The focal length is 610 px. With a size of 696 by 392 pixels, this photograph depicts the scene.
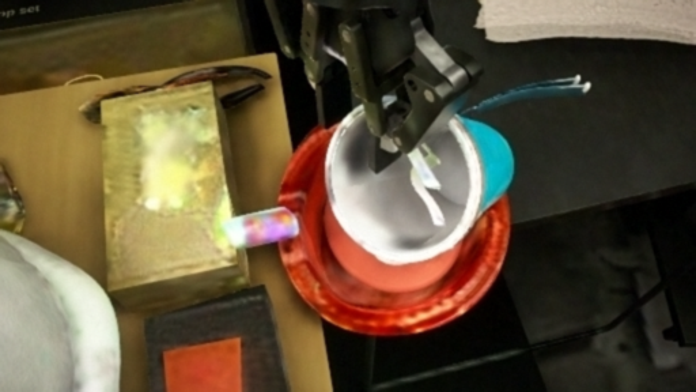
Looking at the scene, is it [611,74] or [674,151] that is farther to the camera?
[611,74]

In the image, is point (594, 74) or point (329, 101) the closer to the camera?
point (329, 101)

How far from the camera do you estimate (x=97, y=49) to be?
747 millimetres

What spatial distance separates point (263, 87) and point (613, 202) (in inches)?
12.20

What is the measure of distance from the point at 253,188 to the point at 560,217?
0.26 metres

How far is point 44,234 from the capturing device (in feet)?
1.56

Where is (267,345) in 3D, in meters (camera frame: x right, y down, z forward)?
(-0.051, 0.093, 0.386)

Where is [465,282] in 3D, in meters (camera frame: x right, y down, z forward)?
(0.082, 0.060, 0.427)

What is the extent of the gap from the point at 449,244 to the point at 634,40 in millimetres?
378

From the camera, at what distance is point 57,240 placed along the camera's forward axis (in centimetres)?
47.2

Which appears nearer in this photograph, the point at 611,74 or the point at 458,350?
the point at 611,74

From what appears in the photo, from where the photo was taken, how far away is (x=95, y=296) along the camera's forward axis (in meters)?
0.38

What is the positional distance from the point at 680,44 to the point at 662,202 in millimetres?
704

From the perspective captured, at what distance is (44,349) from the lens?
34.0 cm

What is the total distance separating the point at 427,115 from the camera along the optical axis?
10.67 inches

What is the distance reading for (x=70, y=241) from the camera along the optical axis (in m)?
0.47

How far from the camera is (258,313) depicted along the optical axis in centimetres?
39.5
